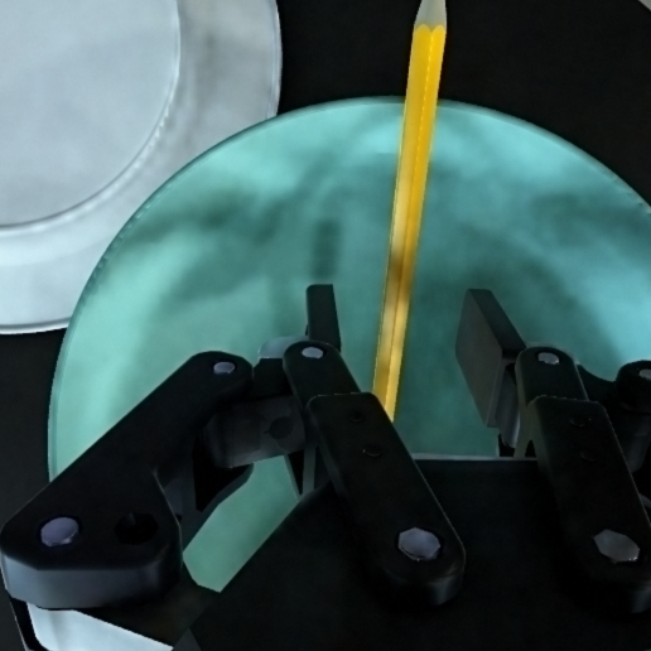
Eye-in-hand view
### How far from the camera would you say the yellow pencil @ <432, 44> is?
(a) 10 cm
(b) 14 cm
b

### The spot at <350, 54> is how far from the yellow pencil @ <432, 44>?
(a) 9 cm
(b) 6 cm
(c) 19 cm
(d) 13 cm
a

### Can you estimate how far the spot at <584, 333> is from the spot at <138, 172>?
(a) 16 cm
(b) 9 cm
a

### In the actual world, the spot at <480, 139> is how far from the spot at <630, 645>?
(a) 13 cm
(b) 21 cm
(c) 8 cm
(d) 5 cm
a

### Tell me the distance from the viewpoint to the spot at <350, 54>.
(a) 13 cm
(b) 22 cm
b

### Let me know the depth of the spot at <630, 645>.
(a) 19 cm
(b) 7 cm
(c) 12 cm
b

